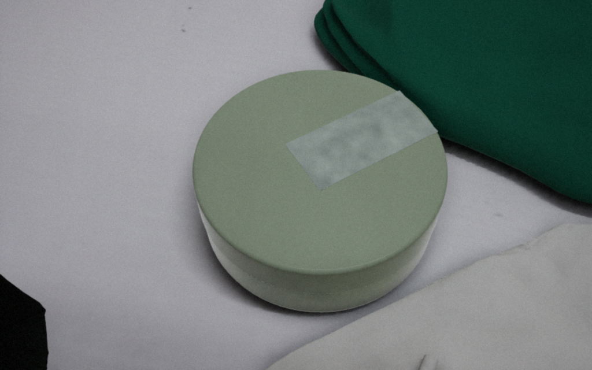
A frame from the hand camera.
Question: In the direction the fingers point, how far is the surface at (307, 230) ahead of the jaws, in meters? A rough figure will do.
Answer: 0.08

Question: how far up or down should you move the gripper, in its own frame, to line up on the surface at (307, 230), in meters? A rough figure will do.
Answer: down by 0.02

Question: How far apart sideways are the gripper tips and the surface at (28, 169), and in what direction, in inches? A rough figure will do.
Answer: left by 4

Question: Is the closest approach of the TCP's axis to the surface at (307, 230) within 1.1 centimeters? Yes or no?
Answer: no

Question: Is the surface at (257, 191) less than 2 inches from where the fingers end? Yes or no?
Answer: no

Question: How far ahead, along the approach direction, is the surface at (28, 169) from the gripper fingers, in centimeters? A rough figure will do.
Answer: 13

